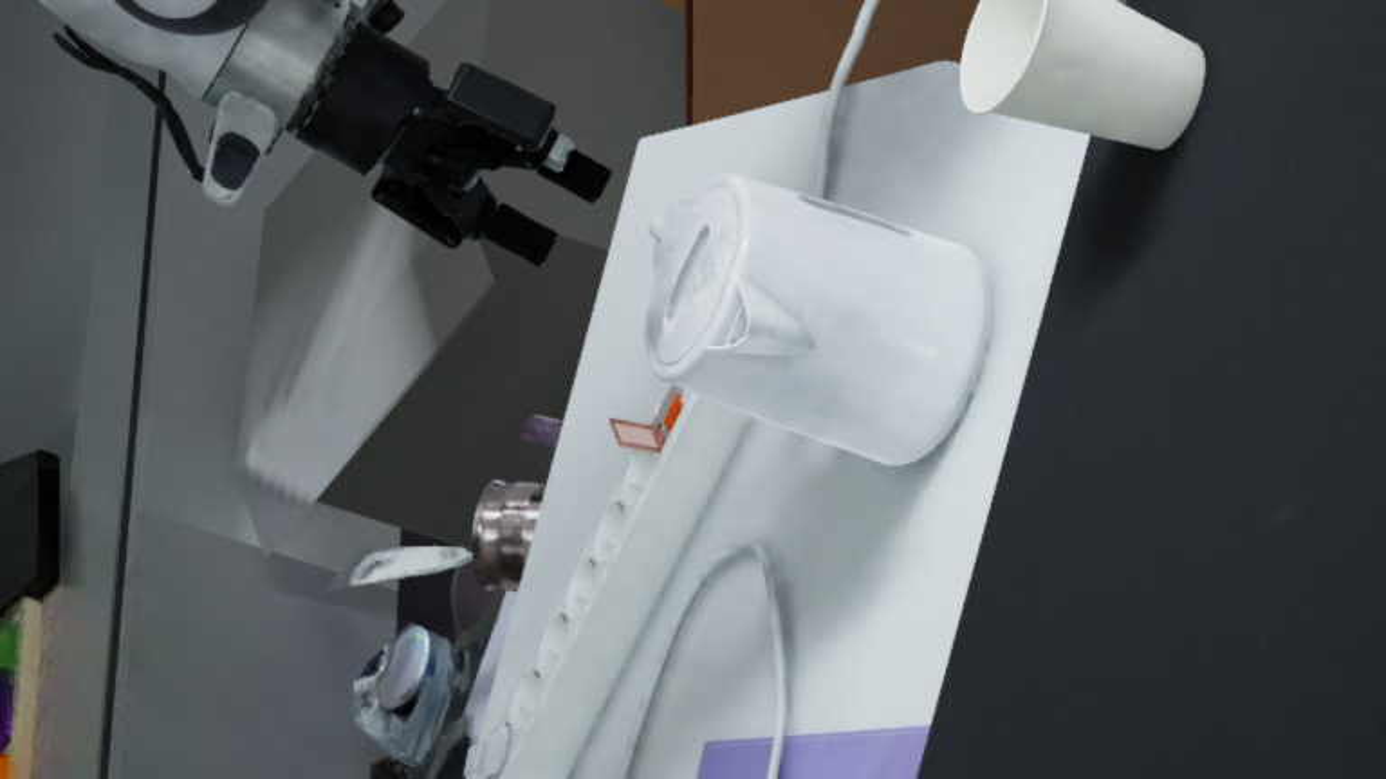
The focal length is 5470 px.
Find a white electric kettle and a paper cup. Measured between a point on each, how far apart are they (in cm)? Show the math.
White electric kettle: at (764, 267), depth ≈ 300.9 cm
Paper cup: at (1076, 44), depth ≈ 285.3 cm
Difference in the image plane ≈ 19.7 cm
Depth difference = 300.9 − 285.3 = 15.6 cm
Total distance = √(difference in the image plane² + depth difference²) = √(19.7² + 15.6²) = 25.1 cm
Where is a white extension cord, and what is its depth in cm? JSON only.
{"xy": [639, 568], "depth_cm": 337.4}
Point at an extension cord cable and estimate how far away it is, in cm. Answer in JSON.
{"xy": [822, 193], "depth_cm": 333.7}
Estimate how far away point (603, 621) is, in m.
3.385
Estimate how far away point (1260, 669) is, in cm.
263.8
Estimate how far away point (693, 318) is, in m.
3.029
